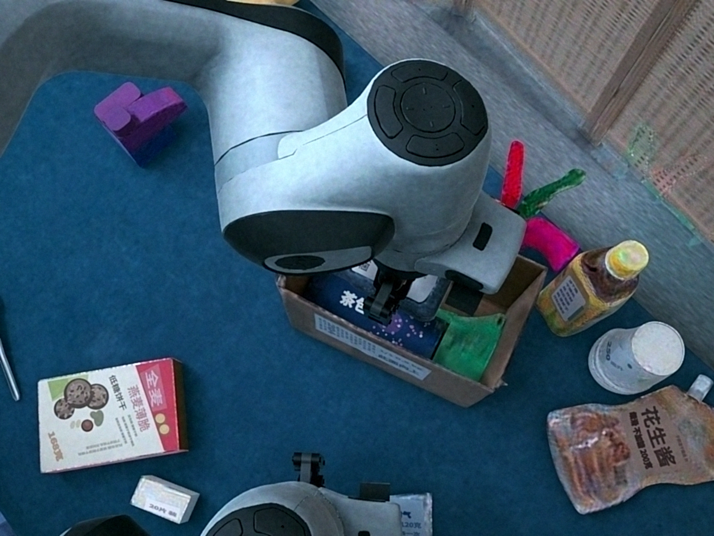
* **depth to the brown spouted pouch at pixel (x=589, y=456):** 0.738 m
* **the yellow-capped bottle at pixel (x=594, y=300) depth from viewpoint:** 0.682 m
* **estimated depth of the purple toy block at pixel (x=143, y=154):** 0.868 m
